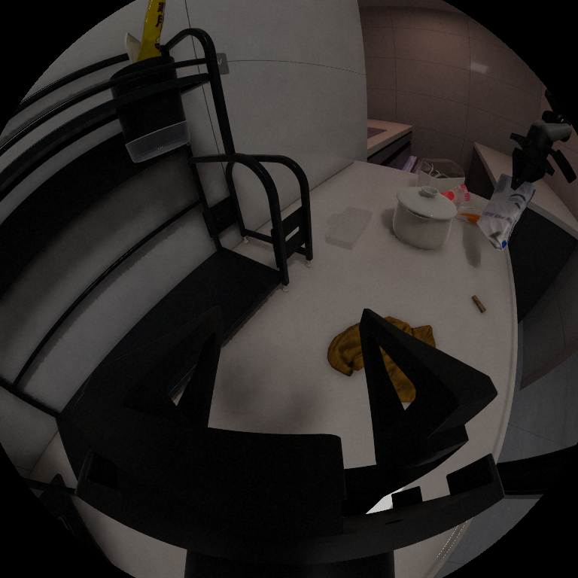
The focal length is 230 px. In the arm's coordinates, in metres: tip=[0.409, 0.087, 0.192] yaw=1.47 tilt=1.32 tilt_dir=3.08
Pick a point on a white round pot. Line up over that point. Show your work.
White round pot: pixel (415, 229)
Going straight down, the gripper lands at: (308, 399)
Error right in the picture ≈ 0.228 m
Error up in the picture ≈ 0.282 m
Picture right, in the arm's axes = (cos(yaw), sin(yaw)) = (cos(1.47), sin(1.47)) = (0.101, 0.995)
Picture up, in the arm's axes = (-sin(yaw), cos(yaw)) = (-0.995, 0.101)
Move = error right × picture right + error up × picture up = 0.228 × (0.101, 0.995) + 0.282 × (-0.995, 0.101) = (-0.258, 0.255) m
Goal = tip + move = (0.409, 0.087) + (-0.258, 0.255) = (0.151, 0.342) m
Length of the move = √((-0.258)² + 0.255²) = 0.363 m
Lined up to begin with (within 0.02 m)? 0.363 ≥ 0.02, so no
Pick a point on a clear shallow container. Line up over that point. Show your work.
Clear shallow container: pixel (345, 226)
Going straight down, the gripper lands at: (308, 399)
Error right in the picture ≈ 0.096 m
Error up in the picture ≈ 0.363 m
Picture right, in the arm's axes = (cos(yaw), sin(yaw)) = (cos(1.47), sin(1.47)) = (0.101, 0.995)
Picture up, in the arm's axes = (-sin(yaw), cos(yaw)) = (-0.995, 0.101)
Move = error right × picture right + error up × picture up = 0.096 × (0.101, 0.995) + 0.363 × (-0.995, 0.101) = (-0.351, 0.132) m
Goal = tip + move = (0.409, 0.087) + (-0.351, 0.132) = (0.058, 0.219) m
Length of the move = √((-0.351)² + 0.132²) = 0.375 m
Lined up to begin with (within 0.02 m)? 0.375 ≥ 0.02, so no
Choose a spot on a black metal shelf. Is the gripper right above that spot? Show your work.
Black metal shelf: pixel (114, 165)
Going straight down, the gripper lands at: (308, 399)
Error right in the picture ≈ -0.228 m
Error up in the picture ≈ 0.185 m
Picture right, in the arm's axes = (cos(yaw), sin(yaw)) = (cos(1.47), sin(1.47)) = (0.101, 0.995)
Picture up, in the arm's axes = (-sin(yaw), cos(yaw)) = (-0.995, 0.101)
Move = error right × picture right + error up × picture up = -0.228 × (0.101, 0.995) + 0.185 × (-0.995, 0.101) = (-0.207, -0.208) m
Goal = tip + move = (0.409, 0.087) + (-0.207, -0.208) = (0.202, -0.121) m
Length of the move = √((-0.207)² + (-0.208)²) = 0.293 m
Lined up (within 0.02 m)? 0.293 ≥ 0.02, so no
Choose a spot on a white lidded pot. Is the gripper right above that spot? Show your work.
White lidded pot: pixel (445, 210)
Going straight down, the gripper lands at: (308, 399)
Error right in the picture ≈ 0.287 m
Error up in the picture ≈ 0.280 m
Picture right, in the arm's axes = (cos(yaw), sin(yaw)) = (cos(1.47), sin(1.47)) = (0.101, 0.995)
Picture up, in the arm's axes = (-sin(yaw), cos(yaw)) = (-0.995, 0.101)
Move = error right × picture right + error up × picture up = 0.287 × (0.101, 0.995) + 0.280 × (-0.995, 0.101) = (-0.250, 0.314) m
Goal = tip + move = (0.409, 0.087) + (-0.250, 0.314) = (0.159, 0.401) m
Length of the move = √((-0.250)² + 0.314²) = 0.401 m
Lined up (within 0.02 m)? 0.401 ≥ 0.02, so no
